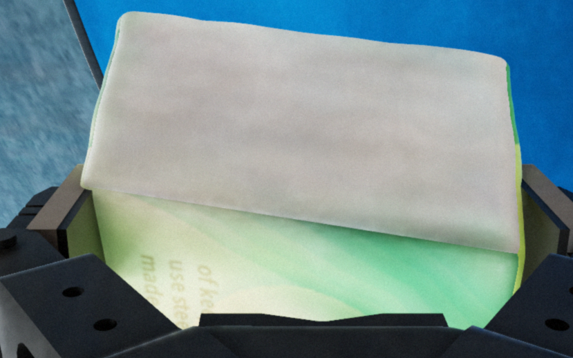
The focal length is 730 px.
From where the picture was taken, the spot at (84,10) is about thirty-five centimetres away.
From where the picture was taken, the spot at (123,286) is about eight centimetres away.
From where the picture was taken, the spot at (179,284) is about fourteen centimetres away.
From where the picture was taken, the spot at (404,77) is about sixteen centimetres away.
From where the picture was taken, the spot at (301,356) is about eight centimetres away.
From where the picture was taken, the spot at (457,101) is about fifteen centimetres away.
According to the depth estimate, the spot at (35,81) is forty centimetres from the camera.
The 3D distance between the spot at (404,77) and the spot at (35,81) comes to twenty-nine centimetres.
